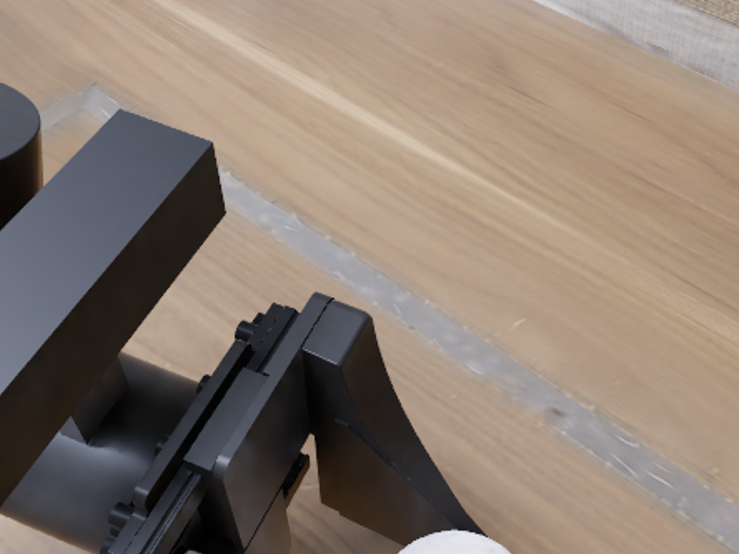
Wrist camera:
Please give distance of the surface at <92, 481> from the surface at <278, 212>. Use millimeters.
=> 287
Distance of the surface at <420, 348> from the lens? Use millimeters.
=> 435
Say the depth of the surface at <112, 501>. Use millimeters.
=> 239
Tell me by how much the surface at <200, 12> is farther from the camera than the surface at <92, 481>. Use millimeters.
=> 419
How far is it from the surface at <200, 12> over to the surface at <75, 391>? Use millimeters.
=> 514
